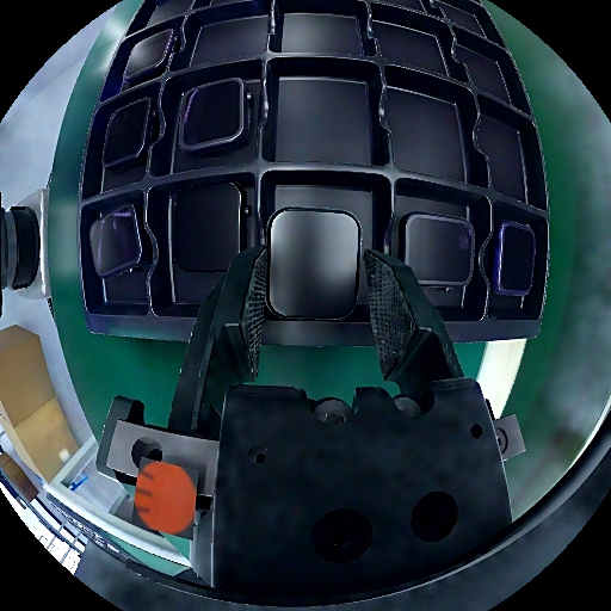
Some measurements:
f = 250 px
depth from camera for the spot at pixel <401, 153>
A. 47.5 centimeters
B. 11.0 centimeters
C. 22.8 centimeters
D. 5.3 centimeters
B.
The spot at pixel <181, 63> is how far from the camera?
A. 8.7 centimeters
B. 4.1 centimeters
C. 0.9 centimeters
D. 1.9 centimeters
A.
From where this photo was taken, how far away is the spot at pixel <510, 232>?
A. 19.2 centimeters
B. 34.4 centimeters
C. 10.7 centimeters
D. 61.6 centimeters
C.
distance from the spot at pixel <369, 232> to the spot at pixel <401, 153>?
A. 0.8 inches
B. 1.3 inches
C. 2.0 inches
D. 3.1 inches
C.
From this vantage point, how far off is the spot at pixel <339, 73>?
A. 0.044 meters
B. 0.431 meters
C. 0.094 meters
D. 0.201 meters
C.
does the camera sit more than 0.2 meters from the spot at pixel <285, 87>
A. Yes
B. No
B.
